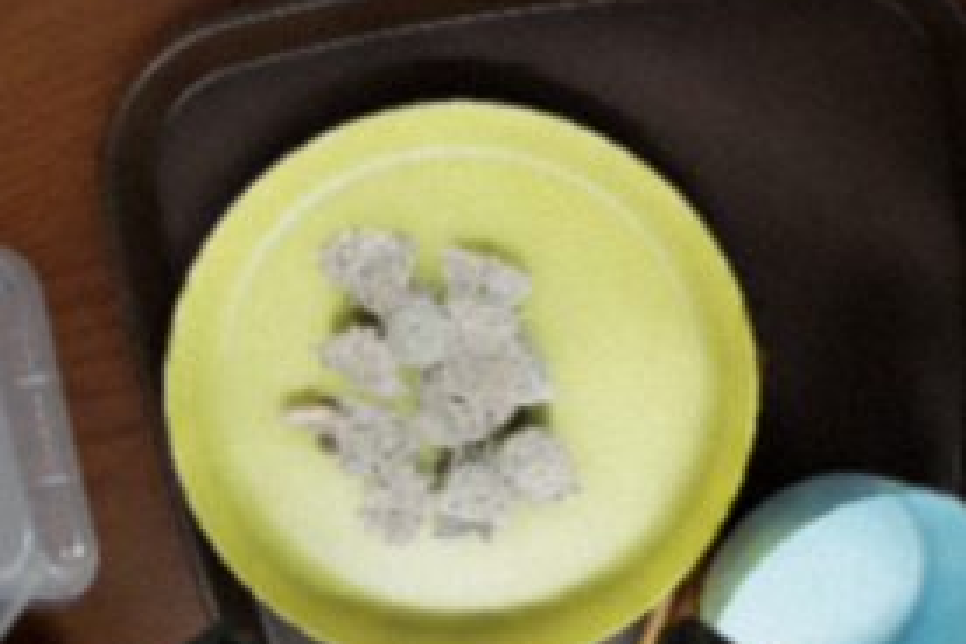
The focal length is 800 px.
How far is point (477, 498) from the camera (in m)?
0.252
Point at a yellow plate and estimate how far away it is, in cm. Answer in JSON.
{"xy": [596, 551], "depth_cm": 27.4}
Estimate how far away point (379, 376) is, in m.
0.245
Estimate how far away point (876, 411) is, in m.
0.266
